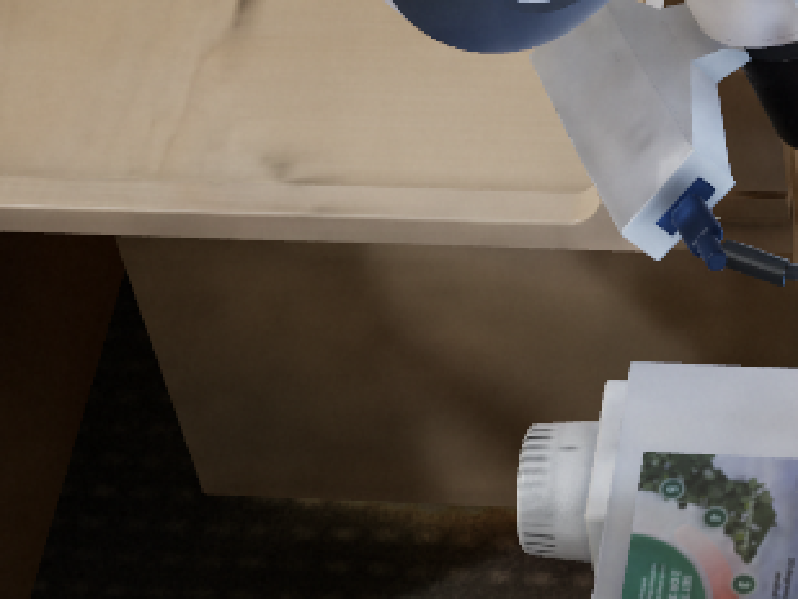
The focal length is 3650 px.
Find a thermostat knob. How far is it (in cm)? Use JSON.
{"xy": [543, 491], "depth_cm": 161.0}
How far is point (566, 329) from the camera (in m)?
2.09
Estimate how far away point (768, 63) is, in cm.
124.1
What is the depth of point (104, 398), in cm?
240.0
